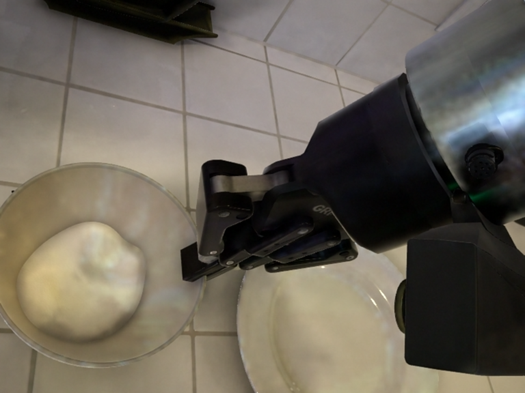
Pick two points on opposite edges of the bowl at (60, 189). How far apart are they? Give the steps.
True span ≈ 12.5 cm
Opposite edges: (103, 163), (103, 367)
Span in the image = 367 - 163 = 204 px
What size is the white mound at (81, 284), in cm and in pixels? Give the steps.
True span ≈ 7.9 cm
Opposite edges: (45, 332), (119, 235)
Span in the image = √((119 - 45)² + (332 - 235)²) = 122 px
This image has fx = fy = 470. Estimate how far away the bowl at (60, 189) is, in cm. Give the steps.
Depth = focal length · true span / span in the image = 470 · 12.5 / 204 = 28.8 cm
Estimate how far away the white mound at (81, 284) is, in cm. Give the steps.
Depth = focal length · true span / span in the image = 470 · 7.9 / 122 = 30.4 cm
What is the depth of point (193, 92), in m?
0.500
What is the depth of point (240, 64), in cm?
56.0
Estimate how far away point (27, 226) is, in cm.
28.7
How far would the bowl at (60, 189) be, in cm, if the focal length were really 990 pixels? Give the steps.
Depth = focal length · true span / span in the image = 990 · 12.5 / 204 = 60.7 cm
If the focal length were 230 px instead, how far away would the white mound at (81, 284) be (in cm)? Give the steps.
Depth = focal length · true span / span in the image = 230 · 7.9 / 122 = 14.9 cm
